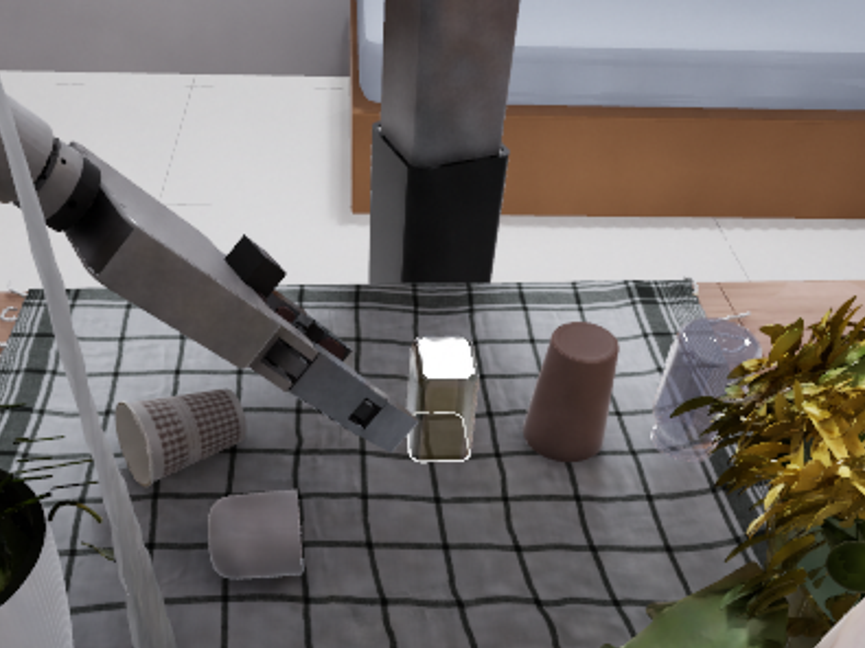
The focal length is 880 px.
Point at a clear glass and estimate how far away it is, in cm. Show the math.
Pixel: (443, 360)
Opposite edges: (443, 337), (443, 461)
Size in the image = 461 - 337 = 124 px
True size ~ 11.1 cm
Distance = focal length * true size / size in the image = 880 * 11.1 / 124 = 78.8 cm
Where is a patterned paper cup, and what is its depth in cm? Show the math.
Pixel: (154, 425)
Opposite edges: (121, 450), (235, 394)
Size in the image = sqrt((235 - 121)**2 + (450 - 394)**2) = 127 px
True size ~ 11.2 cm
Distance = focal length * true size / size in the image = 880 * 11.2 / 127 = 77.6 cm
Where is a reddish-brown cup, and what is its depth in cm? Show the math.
Pixel: (557, 399)
Opposite edges: (559, 461), (582, 321)
Size in the image = sqrt((582 - 559)**2 + (461 - 321)**2) = 142 px
True size ~ 12.6 cm
Distance = focal length * true size / size in the image = 880 * 12.6 / 142 = 78.1 cm
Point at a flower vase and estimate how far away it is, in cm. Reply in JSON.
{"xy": [741, 629], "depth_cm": 46.6}
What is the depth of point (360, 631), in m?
0.667
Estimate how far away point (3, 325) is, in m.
0.923
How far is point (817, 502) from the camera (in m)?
0.456
